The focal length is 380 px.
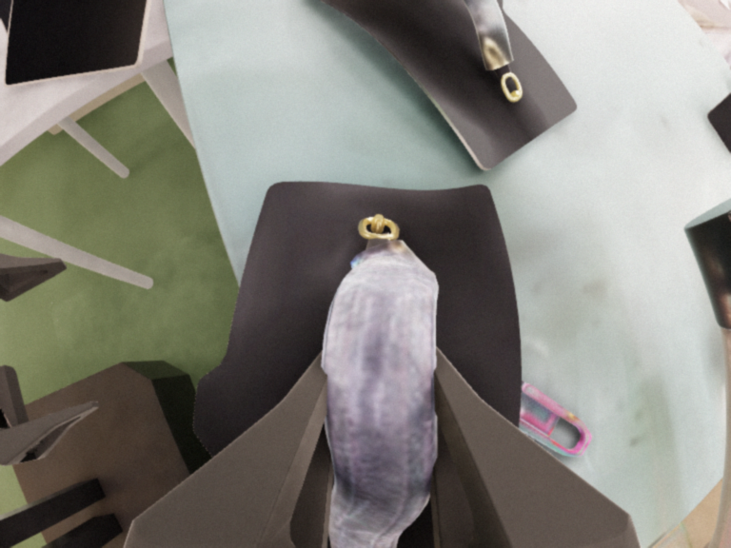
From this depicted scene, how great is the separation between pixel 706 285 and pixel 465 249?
0.126 meters

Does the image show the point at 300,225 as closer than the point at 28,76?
Yes

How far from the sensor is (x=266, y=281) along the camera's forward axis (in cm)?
15.6

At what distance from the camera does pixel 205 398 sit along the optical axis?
0.435 ft

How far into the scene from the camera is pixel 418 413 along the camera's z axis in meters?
0.083

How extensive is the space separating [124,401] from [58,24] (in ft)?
2.394

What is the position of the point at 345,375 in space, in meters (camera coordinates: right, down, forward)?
(-0.005, 0.023, 0.085)

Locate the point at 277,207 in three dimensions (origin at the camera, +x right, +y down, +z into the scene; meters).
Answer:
(-0.044, -0.033, 0.185)

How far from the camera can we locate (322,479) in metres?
0.086

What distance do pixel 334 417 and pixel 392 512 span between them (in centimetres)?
3.7

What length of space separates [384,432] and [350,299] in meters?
0.034

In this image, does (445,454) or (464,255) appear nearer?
(445,454)

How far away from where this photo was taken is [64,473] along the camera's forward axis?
632mm

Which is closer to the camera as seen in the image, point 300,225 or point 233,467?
point 233,467

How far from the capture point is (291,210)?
18.3 cm

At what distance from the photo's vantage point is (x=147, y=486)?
64.6cm

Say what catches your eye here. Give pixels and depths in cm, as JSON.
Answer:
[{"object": "pink thread snips", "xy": [539, 428], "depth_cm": 21.3}]

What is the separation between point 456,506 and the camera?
0.081m
